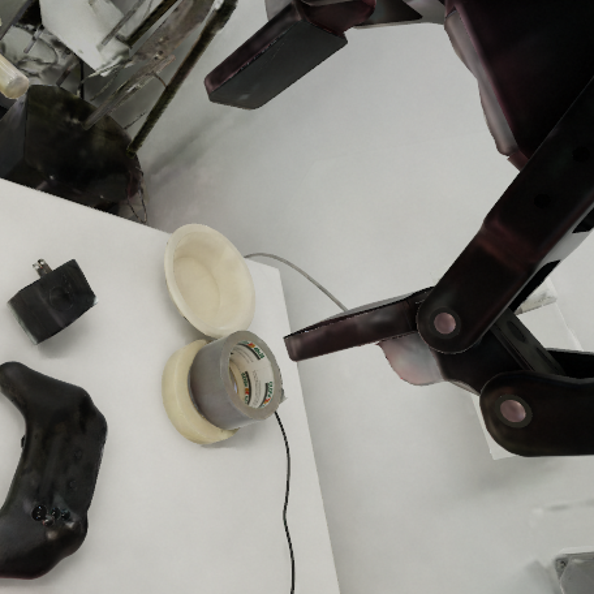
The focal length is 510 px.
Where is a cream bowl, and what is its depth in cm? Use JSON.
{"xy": [212, 285], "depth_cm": 70.4}
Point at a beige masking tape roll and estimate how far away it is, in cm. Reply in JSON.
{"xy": [173, 388], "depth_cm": 55.1}
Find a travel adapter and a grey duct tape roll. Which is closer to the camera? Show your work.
Travel adapter: at (34, 306), depth: about 44.7 cm
Grey duct tape roll: at (219, 408), depth: about 54.7 cm
Compare the depths: 44.7 < 54.7
Closer to the camera: travel adapter
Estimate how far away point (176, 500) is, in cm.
52.0
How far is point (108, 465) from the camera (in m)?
0.482
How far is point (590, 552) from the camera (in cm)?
46.5
